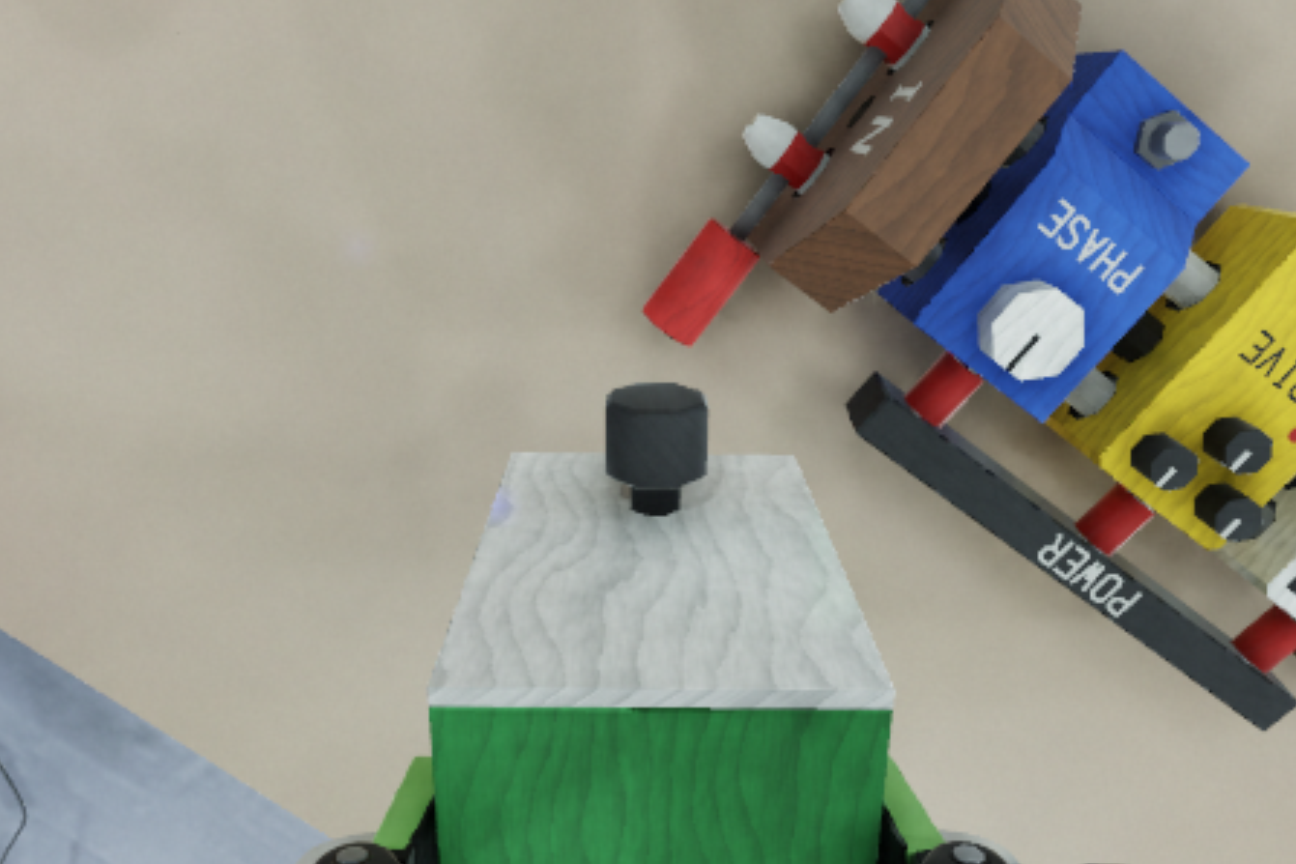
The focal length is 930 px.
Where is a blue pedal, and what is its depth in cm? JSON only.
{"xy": [1097, 271], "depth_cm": 27.4}
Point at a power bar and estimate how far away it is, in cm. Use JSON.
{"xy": [1149, 616], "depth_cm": 30.8}
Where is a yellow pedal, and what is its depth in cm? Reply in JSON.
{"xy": [1216, 439], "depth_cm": 28.2}
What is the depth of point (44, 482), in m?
0.35
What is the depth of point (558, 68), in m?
0.31
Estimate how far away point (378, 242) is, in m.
0.32
